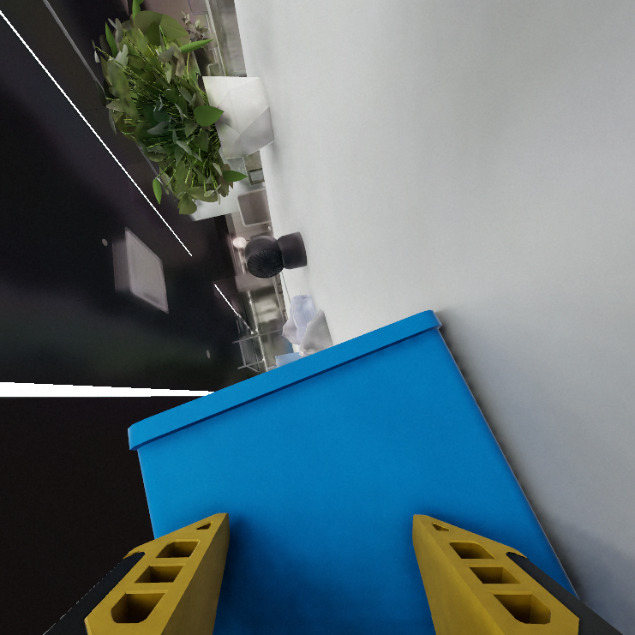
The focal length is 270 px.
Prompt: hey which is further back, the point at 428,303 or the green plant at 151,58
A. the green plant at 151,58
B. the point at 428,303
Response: A.

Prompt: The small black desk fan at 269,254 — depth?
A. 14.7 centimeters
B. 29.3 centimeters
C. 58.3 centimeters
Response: C.

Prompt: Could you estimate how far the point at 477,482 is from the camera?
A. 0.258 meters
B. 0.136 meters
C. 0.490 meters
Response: B.

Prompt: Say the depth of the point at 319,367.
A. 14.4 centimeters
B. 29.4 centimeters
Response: A.

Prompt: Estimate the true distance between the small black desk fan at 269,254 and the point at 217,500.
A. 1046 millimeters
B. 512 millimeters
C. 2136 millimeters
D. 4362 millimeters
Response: B.

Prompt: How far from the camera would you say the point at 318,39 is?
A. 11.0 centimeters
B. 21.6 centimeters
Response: B.

